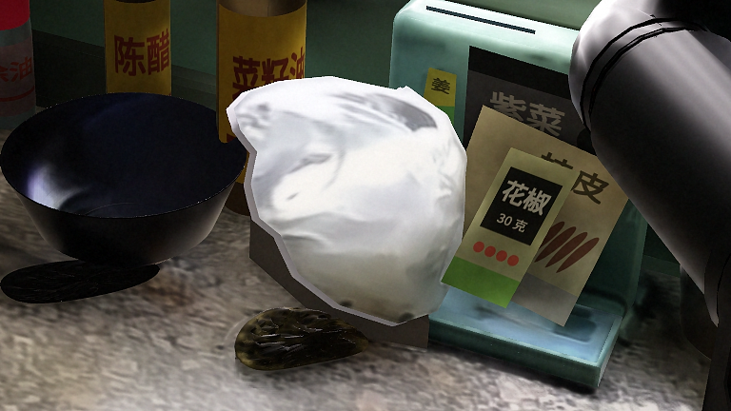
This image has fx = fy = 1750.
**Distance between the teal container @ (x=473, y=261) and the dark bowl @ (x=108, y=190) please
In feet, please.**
1.3

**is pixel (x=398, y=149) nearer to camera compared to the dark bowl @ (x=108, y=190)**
yes

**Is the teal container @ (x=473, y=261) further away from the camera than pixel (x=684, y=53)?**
yes

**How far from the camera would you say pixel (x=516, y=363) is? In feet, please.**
4.7

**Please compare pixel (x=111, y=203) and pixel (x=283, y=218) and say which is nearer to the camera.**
pixel (x=283, y=218)

